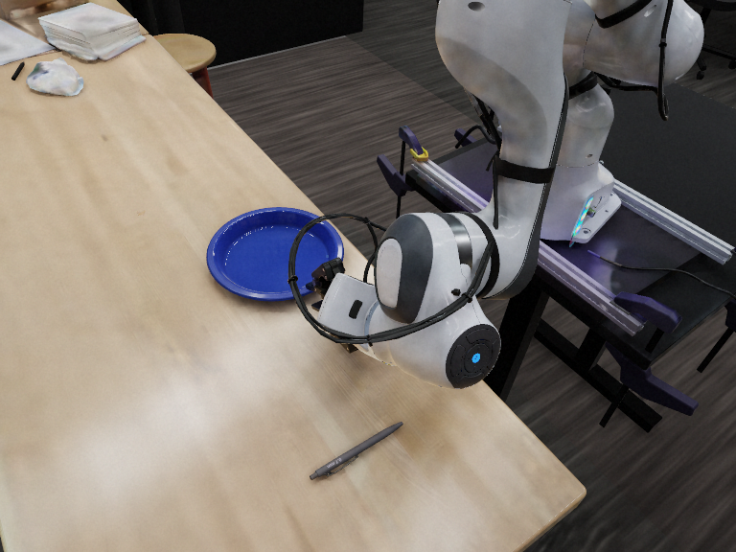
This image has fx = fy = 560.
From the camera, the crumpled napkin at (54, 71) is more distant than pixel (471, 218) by 690 mm.
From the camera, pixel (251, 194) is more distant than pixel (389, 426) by 336 mm.
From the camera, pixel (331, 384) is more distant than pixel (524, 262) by 173 mm.
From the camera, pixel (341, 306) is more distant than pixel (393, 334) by 145 mm.
